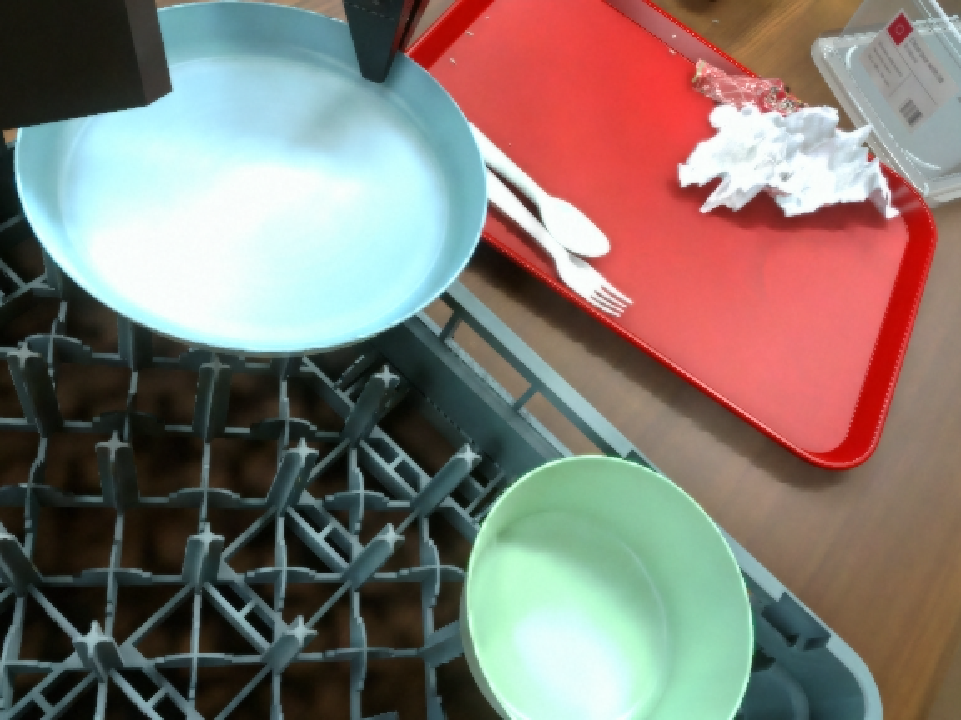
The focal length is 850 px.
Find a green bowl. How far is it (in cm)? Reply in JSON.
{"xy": [591, 630], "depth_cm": 36.3}
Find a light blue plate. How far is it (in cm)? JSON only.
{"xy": [256, 134], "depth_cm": 37.6}
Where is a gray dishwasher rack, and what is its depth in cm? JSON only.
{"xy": [454, 404], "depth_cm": 46.0}
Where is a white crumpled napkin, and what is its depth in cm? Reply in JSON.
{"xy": [840, 180], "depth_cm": 65.5}
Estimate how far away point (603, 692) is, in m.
0.35
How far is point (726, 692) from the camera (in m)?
0.33
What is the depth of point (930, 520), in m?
0.58
